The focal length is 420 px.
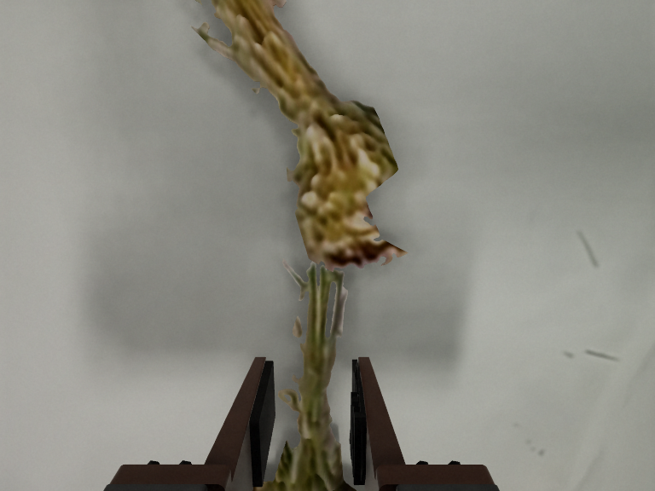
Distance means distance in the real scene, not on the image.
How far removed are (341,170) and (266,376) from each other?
77 millimetres

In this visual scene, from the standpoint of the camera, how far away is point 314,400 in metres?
0.18

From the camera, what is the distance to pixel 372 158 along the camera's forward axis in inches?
5.78

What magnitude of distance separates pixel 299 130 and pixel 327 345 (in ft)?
0.29

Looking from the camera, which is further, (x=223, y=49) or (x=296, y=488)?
(x=296, y=488)

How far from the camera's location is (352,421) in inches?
5.47

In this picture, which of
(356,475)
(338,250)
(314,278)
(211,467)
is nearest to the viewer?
(211,467)

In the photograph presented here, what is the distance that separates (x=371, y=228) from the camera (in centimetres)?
15.8

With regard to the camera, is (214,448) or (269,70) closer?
(214,448)

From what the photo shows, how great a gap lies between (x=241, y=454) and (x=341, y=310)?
0.07m

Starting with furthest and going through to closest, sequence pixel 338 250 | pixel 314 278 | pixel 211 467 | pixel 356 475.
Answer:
pixel 314 278, pixel 338 250, pixel 356 475, pixel 211 467

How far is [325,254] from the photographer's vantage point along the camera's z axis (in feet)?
0.52

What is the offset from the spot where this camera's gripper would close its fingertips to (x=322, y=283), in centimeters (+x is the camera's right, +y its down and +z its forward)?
(0.4, -4.0, 1.1)

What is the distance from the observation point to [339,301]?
0.584 feet

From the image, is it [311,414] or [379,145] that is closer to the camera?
[379,145]

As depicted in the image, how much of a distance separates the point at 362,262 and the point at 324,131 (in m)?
0.05

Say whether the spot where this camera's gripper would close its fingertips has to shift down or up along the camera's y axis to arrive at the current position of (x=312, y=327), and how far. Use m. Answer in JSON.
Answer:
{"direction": "up", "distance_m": 0.021}

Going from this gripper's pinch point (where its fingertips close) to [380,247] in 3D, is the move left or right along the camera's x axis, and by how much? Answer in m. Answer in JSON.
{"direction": "right", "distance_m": 0.026}

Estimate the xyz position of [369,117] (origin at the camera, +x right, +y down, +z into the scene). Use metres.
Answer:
(0.015, -0.045, 0.148)

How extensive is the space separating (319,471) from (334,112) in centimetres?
14.6

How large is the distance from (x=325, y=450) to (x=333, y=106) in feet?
0.47

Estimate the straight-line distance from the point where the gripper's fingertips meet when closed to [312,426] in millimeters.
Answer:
29

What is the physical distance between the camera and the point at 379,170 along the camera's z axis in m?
0.15

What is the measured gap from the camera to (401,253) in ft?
0.53

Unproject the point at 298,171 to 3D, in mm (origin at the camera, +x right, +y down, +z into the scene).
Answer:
(-10, -27, 154)

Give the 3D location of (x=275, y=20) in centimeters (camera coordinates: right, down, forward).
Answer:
(-1.8, -7.8, 14.6)

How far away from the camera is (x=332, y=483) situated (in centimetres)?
18.5
